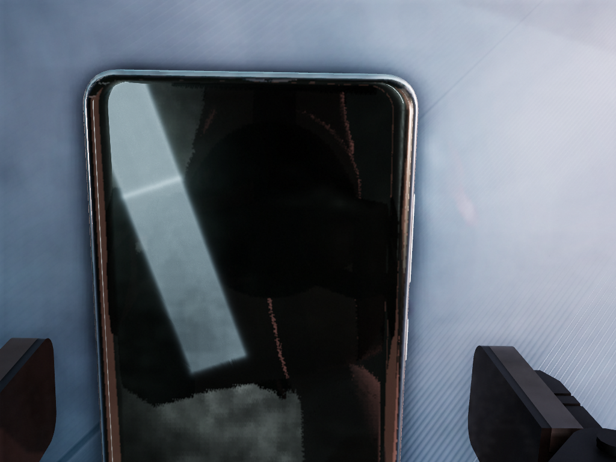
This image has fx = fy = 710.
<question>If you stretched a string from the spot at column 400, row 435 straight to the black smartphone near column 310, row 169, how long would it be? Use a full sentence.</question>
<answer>The direct distance between the spot at column 400, row 435 and the black smartphone near column 310, row 169 works out to 72 mm.</answer>
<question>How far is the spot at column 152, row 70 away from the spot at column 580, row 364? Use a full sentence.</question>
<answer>The vector from the spot at column 152, row 70 to the spot at column 580, row 364 has a length of 130 mm.</answer>
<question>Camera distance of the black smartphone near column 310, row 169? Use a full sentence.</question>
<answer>The image puts the black smartphone near column 310, row 169 at a depth of 161 mm.</answer>
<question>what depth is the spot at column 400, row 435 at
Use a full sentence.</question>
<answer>From the lens, the spot at column 400, row 435 is about 180 mm away.</answer>
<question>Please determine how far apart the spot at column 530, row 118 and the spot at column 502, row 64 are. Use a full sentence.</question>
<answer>The estimated distance from the spot at column 502, row 64 to the spot at column 530, row 118 is 15 mm.</answer>
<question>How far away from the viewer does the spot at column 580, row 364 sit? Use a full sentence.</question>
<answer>The camera depth at the spot at column 580, row 364 is 185 mm.</answer>
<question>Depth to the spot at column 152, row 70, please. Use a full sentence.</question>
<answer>Relative to the camera, the spot at column 152, row 70 sits at a depth of 159 mm.</answer>
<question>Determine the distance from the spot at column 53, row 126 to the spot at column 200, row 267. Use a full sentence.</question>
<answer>The vector from the spot at column 53, row 126 to the spot at column 200, row 267 has a length of 47 mm.</answer>
